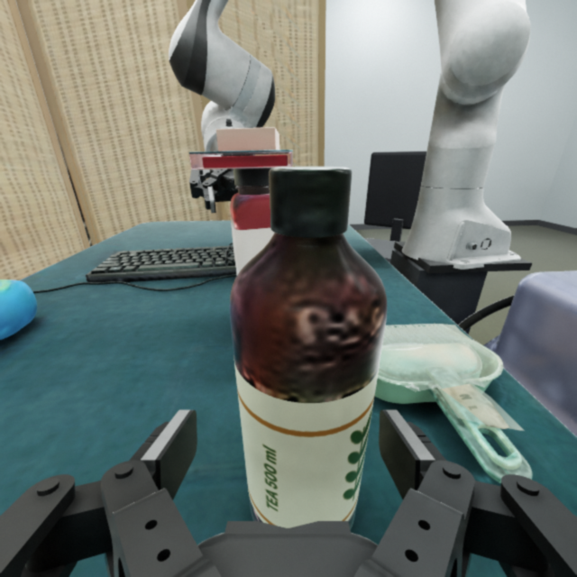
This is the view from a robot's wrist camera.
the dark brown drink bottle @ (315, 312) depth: 88 mm.
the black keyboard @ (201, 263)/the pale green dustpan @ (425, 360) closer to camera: The pale green dustpan.
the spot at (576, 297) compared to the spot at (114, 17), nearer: The spot at (576, 297).
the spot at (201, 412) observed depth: 248 mm.
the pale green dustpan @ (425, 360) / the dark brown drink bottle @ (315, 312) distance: 211 mm.
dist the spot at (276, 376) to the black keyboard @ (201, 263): 492 mm.
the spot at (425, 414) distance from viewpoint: 245 mm.
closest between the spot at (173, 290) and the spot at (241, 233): The spot at (241, 233).
